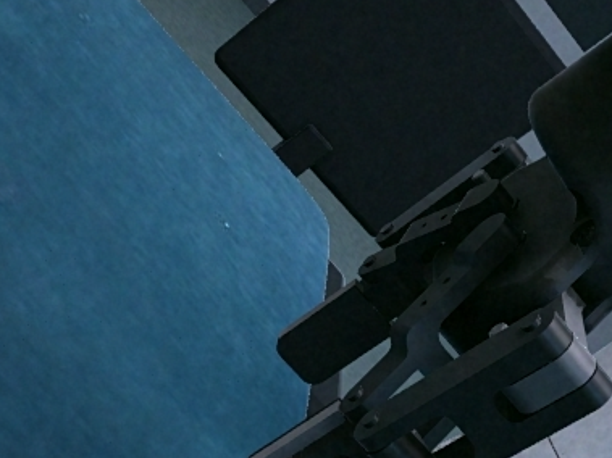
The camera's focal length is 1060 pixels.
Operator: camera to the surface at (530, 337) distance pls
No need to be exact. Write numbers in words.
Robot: twenty-four centimetres
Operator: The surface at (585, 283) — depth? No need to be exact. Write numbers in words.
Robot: twenty-six centimetres
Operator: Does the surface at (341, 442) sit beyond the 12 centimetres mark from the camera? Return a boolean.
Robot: true
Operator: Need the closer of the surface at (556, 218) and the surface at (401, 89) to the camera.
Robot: the surface at (556, 218)
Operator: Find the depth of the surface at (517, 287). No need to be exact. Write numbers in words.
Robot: twenty-seven centimetres
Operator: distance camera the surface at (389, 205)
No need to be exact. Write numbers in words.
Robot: one hundred eighty-three centimetres
